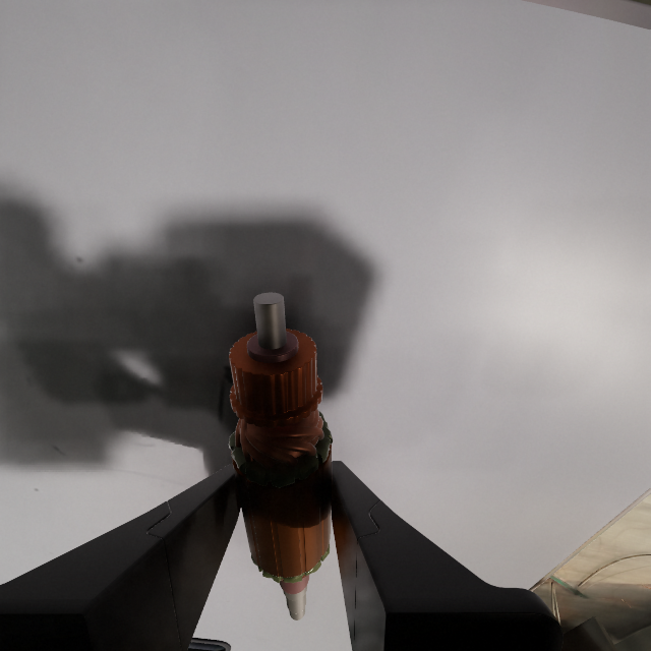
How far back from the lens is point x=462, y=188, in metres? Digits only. 0.088
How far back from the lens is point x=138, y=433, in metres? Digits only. 0.128
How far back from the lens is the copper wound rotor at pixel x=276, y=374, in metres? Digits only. 0.080
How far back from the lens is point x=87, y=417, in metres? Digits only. 0.124
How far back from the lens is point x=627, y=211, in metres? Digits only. 0.092
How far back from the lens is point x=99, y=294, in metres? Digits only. 0.100
